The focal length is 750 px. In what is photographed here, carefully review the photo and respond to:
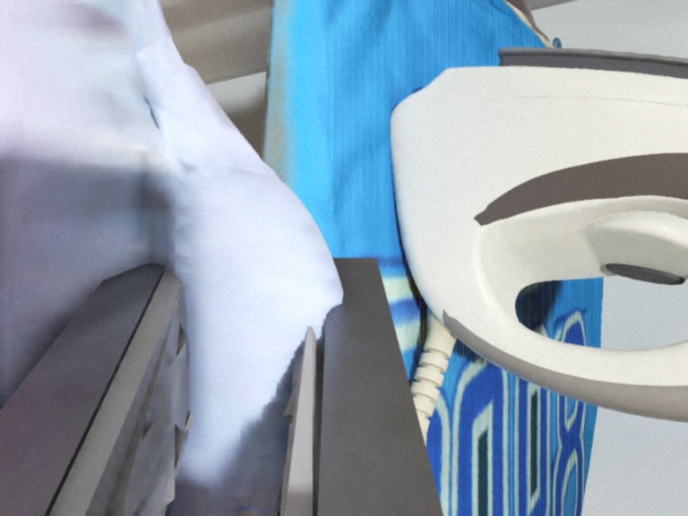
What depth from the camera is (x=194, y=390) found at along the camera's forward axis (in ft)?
0.210

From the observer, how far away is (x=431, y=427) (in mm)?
377

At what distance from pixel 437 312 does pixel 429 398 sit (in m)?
0.039

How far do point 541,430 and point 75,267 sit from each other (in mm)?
554

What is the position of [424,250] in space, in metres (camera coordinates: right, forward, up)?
(0.036, 0.338, 0.003)

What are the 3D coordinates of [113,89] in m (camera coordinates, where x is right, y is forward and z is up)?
(-0.020, 0.065, 0.015)

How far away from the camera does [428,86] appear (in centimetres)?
34.5

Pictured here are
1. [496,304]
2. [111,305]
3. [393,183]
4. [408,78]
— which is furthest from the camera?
[408,78]

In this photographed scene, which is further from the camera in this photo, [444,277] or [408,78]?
[408,78]

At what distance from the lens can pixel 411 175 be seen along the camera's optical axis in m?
0.342

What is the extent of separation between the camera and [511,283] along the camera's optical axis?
0.370 meters

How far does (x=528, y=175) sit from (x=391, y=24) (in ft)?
0.357

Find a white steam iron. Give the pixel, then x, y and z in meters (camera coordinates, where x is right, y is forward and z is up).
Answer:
(575, 167), at (0.093, 0.301, 0.036)

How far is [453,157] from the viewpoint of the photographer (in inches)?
13.02

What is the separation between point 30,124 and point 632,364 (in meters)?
0.284

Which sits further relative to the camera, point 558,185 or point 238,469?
point 558,185

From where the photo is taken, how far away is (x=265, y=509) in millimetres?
64

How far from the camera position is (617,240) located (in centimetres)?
31.9
